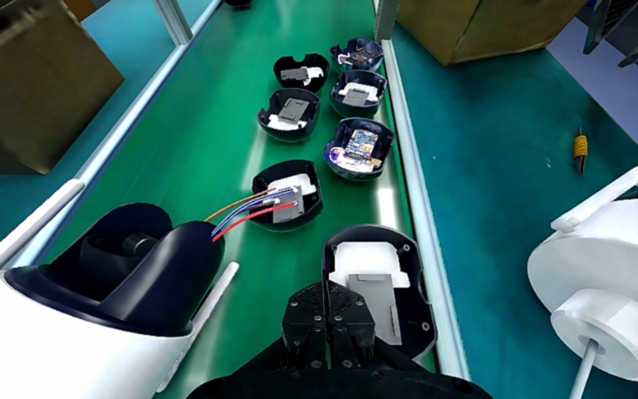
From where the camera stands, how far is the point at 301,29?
596mm

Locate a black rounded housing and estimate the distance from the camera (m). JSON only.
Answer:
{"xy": [301, 105], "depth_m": 0.379}

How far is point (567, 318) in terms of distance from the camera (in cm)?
16.8

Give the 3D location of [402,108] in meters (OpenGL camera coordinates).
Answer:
(0.160, 0.174, -0.403)

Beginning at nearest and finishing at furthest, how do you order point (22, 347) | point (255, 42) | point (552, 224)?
point (22, 347)
point (552, 224)
point (255, 42)

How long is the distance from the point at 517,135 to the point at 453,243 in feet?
0.839

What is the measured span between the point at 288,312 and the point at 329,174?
0.792ft

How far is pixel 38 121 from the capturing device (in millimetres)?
333

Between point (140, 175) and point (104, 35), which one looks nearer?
point (140, 175)

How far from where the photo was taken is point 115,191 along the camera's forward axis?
332 millimetres

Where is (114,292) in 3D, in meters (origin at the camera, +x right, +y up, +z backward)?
(-0.140, -0.063, -0.143)

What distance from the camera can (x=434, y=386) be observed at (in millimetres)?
57

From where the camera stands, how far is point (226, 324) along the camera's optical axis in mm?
238

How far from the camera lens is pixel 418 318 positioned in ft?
0.613

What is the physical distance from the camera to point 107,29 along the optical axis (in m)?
0.611

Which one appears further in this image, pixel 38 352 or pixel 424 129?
pixel 424 129

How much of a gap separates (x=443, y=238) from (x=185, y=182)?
39.1cm

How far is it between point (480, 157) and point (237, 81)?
0.508m
